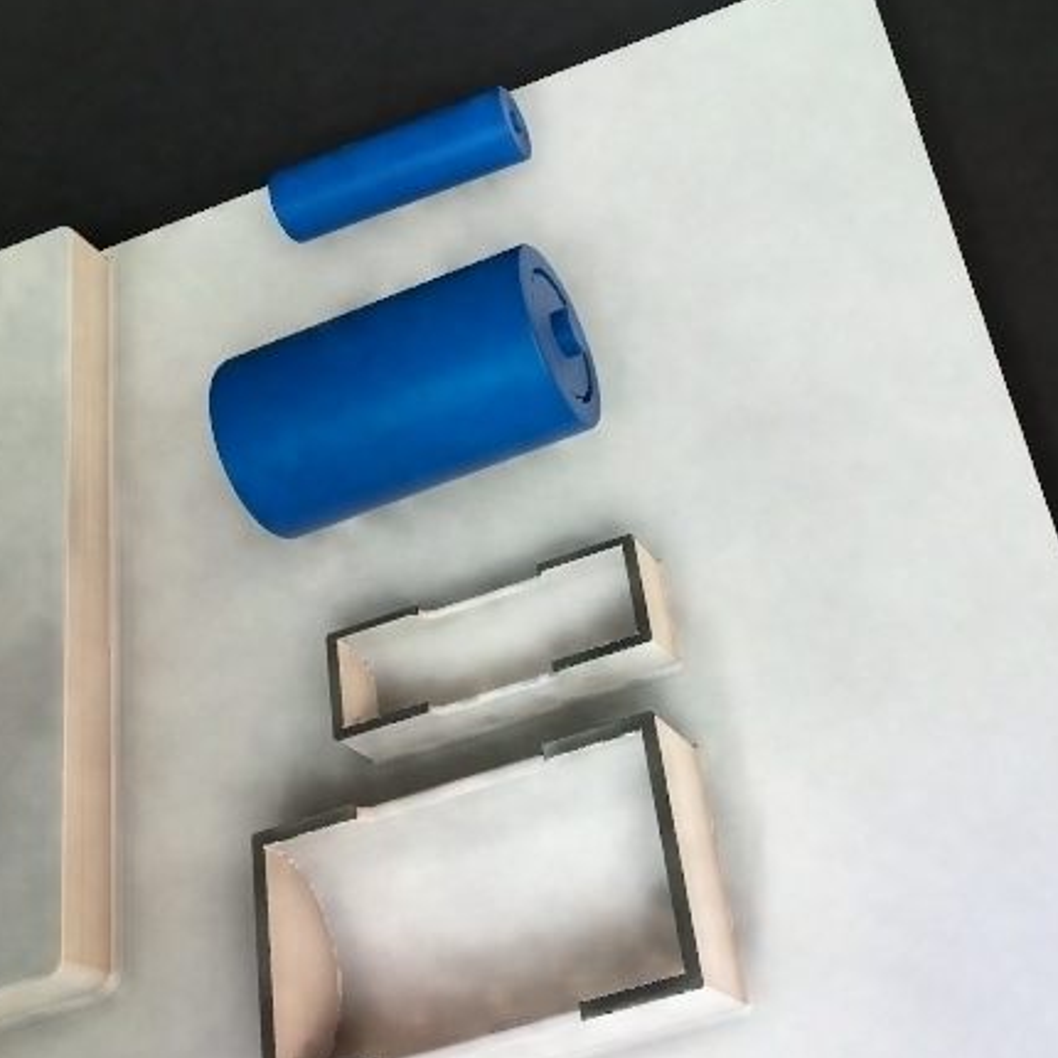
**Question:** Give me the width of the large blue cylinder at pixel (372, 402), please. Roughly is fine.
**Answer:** 3 centimetres

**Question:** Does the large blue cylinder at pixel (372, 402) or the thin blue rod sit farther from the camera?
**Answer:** the thin blue rod

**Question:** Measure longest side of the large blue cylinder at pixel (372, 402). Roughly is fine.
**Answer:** 6 centimetres

